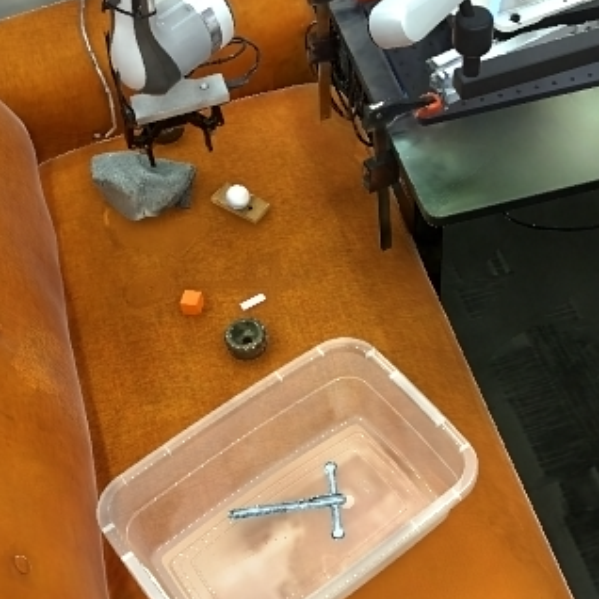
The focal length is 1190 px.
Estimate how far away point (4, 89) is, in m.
1.899
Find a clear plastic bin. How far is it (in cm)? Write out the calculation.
Location: (191, 481)
Endpoints: (148, 596), (427, 397)
Size in the image = sqrt((427 - 148)^2 + (596 - 397)^2) = 343 px
Real size ≈ 40.6 cm
Depth = focal length * real size / size in the image = 1190 * 40.6 / 343 = 140.9 cm
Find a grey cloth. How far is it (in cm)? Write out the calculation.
Location: (151, 191)
Endpoints: (92, 177), (189, 197)
Size in the image = sqrt((189 - 92)^2 + (197 - 177)^2) = 99 px
Real size ≈ 15.2 cm
Depth = focal length * real size / size in the image = 1190 * 15.2 / 99 = 182.7 cm
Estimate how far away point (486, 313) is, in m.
2.291
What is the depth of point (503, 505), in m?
1.560
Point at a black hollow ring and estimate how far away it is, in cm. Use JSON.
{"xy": [242, 330], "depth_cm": 170.2}
